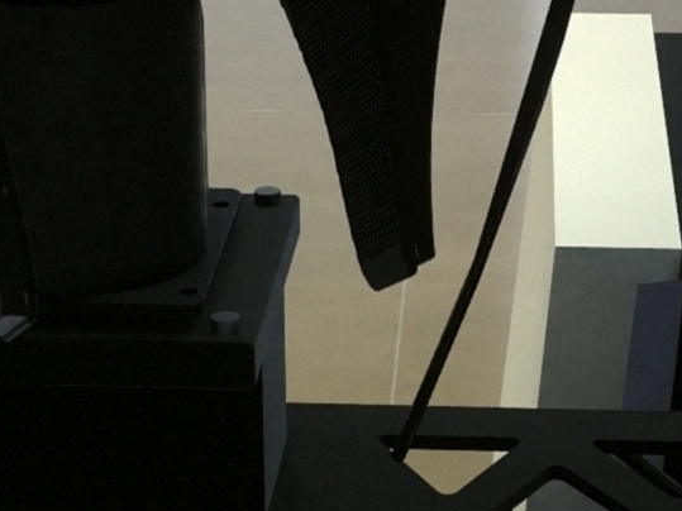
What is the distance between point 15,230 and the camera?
511 mm

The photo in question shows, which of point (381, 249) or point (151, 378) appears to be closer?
point (381, 249)

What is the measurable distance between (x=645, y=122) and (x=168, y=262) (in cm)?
48.0

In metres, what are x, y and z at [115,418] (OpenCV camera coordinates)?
(-0.066, 0.048, 0.866)

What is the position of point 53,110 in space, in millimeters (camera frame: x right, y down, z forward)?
(-76, -39, 782)

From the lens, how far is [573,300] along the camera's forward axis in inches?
43.50

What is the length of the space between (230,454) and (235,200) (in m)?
0.075

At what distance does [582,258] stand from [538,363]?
0.052 metres

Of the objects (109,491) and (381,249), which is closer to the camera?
(381,249)

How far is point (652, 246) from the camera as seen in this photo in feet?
3.659

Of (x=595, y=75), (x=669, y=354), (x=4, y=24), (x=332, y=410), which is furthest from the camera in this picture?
(x=595, y=75)

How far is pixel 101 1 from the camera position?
2.567ft

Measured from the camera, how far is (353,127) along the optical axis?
21.90 inches

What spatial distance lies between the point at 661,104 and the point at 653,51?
3.06 inches

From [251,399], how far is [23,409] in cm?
6.8

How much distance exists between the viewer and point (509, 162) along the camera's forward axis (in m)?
0.814

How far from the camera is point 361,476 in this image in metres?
0.904

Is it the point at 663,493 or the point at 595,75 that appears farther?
the point at 595,75

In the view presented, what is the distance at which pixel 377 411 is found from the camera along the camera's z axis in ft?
3.113

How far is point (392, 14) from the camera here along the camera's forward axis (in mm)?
540

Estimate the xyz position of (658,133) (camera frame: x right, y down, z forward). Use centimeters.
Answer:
(13.4, -5.1, 123.9)

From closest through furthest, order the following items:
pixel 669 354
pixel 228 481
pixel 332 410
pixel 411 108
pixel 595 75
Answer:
pixel 411 108, pixel 228 481, pixel 332 410, pixel 669 354, pixel 595 75

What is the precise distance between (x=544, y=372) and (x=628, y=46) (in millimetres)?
284
